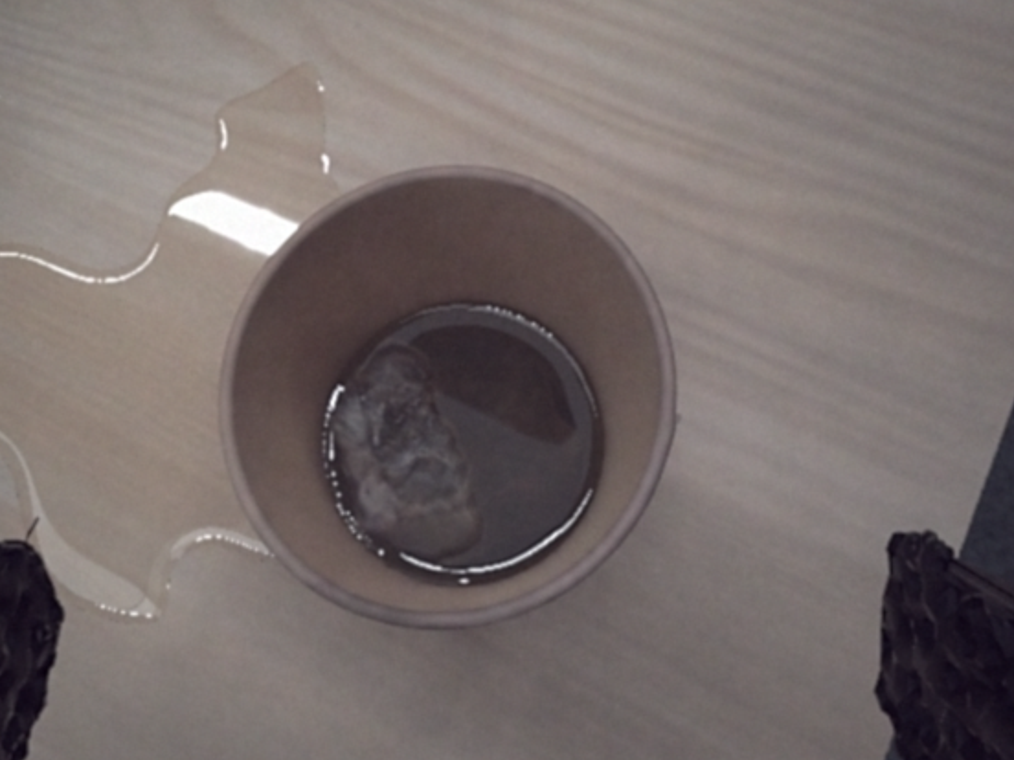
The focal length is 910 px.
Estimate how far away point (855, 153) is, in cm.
23.5
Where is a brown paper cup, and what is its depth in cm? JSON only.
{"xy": [542, 412], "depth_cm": 19.0}
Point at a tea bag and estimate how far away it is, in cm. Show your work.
Pixel: (428, 511)
Edge pixels: (369, 359), (432, 563)
Size in the image = sqrt((432 - 369)**2 + (563 - 359)**2) = 214 px
Actual size ~ 4.4 cm
Distance from the camera = focal length * actual size / size in the image = 910 * 4.4 / 214 = 18.7 cm
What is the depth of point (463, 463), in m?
0.188
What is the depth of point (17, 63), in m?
0.264
